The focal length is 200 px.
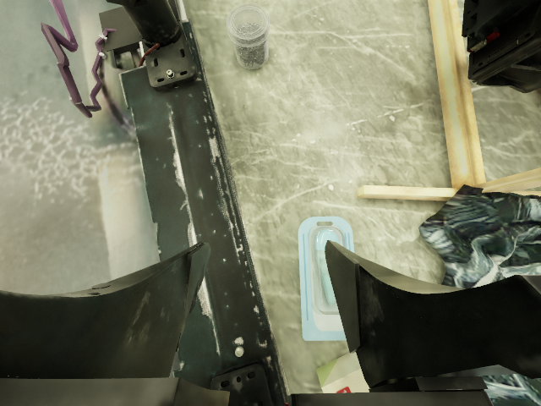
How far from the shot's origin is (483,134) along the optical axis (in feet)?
0.961

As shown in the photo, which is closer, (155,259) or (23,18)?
(155,259)

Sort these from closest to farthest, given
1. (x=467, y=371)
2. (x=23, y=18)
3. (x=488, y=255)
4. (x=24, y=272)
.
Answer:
(x=467, y=371)
(x=488, y=255)
(x=24, y=272)
(x=23, y=18)

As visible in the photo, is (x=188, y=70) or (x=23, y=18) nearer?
(x=188, y=70)

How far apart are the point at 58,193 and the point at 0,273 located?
0.135 metres

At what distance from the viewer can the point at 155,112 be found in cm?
31.3

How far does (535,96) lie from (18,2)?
2.899 feet

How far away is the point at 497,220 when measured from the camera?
0.227m

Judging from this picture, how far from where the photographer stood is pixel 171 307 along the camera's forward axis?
0.331ft

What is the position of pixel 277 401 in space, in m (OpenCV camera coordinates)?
(0.009, 0.240, 0.243)

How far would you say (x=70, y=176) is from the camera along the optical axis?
0.304m

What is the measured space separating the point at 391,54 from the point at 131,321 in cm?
44.5

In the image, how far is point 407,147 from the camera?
0.293 meters

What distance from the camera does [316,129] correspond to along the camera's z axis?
0.302m

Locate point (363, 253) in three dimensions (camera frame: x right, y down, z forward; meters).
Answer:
(0.126, 0.068, 0.271)

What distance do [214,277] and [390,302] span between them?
0.778 ft

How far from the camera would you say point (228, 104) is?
0.314 metres
